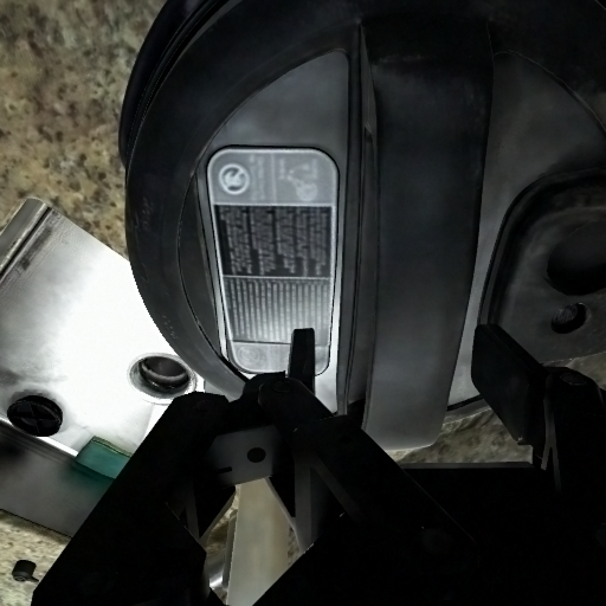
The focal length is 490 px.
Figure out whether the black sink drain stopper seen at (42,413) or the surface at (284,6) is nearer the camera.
the surface at (284,6)

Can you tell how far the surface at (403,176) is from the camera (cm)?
13.4 cm

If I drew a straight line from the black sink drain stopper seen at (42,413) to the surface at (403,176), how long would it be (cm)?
83.4 cm

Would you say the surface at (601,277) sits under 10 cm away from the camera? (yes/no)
no

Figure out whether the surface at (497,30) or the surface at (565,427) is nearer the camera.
the surface at (565,427)

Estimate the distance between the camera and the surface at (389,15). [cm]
14.5 cm

